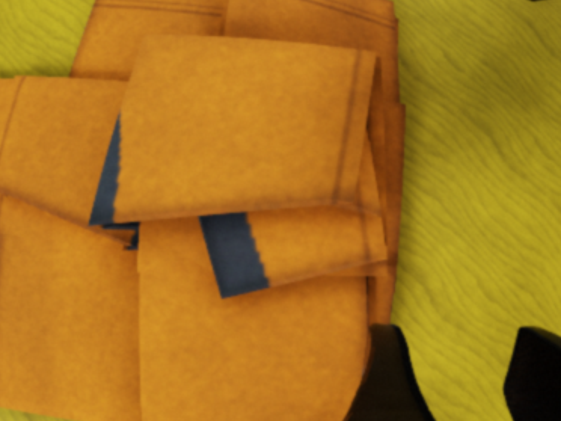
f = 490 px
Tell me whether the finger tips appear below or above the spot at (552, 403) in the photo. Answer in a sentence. The finger tips appear above the spot at (552, 403) in the photo.
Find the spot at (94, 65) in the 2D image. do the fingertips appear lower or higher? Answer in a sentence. In the 2D image, the fingertips appear lower than the spot at (94, 65).
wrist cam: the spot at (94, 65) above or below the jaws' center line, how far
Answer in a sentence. That's 7.2 cm up, gripper frame.
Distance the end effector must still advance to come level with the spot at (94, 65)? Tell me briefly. 11.7 cm forward.
